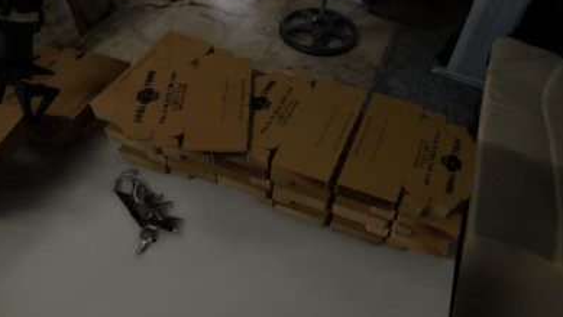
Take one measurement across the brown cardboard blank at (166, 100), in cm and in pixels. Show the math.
True size ≈ 22.0 cm
Opposite edges: (121, 98), (248, 105)
Size in the image = √((248 - 121)² + (105 - 98)²) = 127 px
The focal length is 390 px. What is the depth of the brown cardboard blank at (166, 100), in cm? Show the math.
Depth = focal length · true size / size in the image = 390 · 22.0 / 127 = 67.6 cm
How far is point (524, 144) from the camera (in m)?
1.453
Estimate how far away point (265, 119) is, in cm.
71.2
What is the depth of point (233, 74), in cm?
76.4
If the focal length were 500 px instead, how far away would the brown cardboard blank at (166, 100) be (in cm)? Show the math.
Depth = focal length · true size / size in the image = 500 · 22.0 / 127 = 86.6 cm
